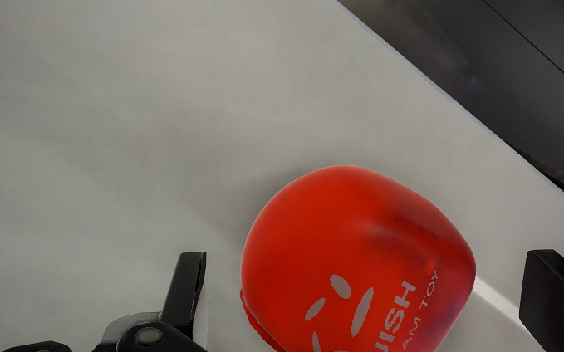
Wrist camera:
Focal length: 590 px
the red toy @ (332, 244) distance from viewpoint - 5 inches
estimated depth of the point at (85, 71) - 7 inches
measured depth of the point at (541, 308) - 6 inches
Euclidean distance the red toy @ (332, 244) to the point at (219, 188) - 2 inches
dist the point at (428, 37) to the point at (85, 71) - 37 inches
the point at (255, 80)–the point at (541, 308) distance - 4 inches
